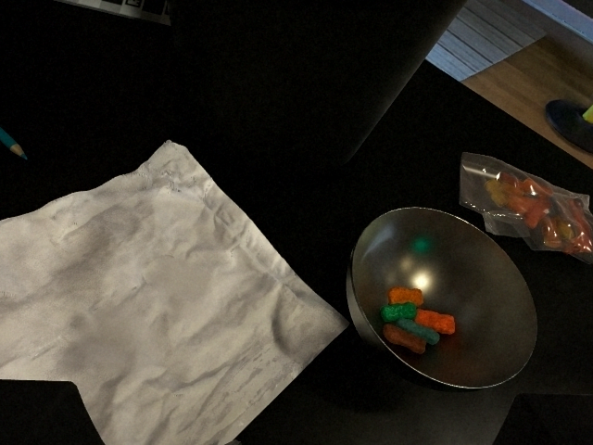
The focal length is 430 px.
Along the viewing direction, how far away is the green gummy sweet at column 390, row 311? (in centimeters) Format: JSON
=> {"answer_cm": 30.4}
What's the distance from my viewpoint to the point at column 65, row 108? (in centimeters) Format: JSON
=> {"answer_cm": 35.8}
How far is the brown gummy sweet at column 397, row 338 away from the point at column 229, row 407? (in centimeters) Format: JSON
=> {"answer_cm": 11.9}
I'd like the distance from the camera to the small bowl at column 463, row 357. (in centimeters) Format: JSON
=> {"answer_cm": 28.7}
